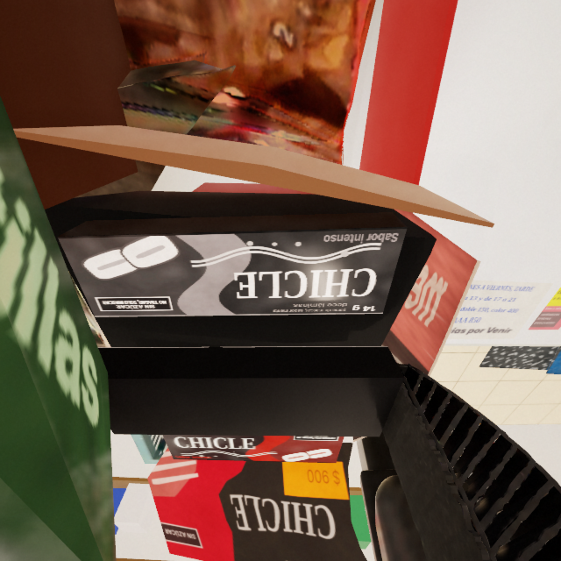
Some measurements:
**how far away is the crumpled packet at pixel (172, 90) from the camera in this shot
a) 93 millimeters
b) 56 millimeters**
a

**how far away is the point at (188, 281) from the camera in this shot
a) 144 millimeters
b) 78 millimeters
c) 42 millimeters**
b

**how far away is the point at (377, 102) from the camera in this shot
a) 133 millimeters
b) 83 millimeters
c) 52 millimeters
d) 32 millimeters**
a

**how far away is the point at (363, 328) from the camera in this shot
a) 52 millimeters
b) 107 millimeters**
b

